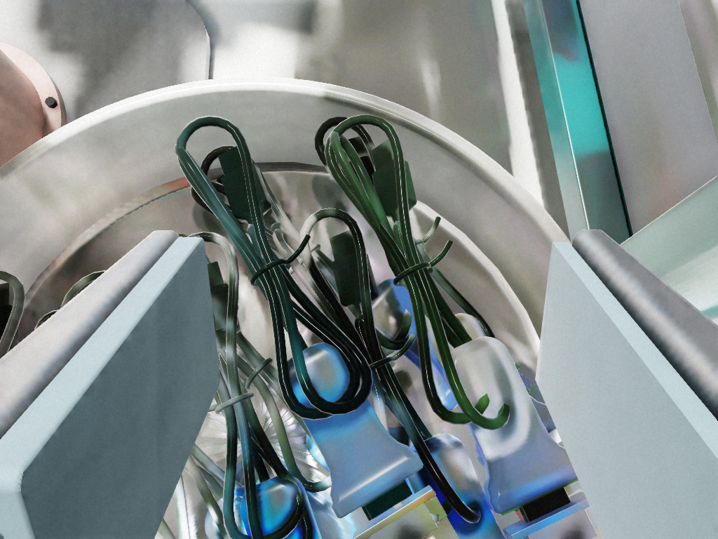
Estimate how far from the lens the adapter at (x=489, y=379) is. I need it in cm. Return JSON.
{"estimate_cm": 21}
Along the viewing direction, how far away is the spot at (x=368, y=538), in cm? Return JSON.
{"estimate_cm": 20}
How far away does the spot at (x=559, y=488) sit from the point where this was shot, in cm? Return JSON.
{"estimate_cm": 20}
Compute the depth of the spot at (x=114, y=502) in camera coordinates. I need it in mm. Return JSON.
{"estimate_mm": 49}
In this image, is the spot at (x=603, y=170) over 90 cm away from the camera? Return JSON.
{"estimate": false}
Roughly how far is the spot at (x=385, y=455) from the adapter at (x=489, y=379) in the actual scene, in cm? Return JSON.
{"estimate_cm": 4}
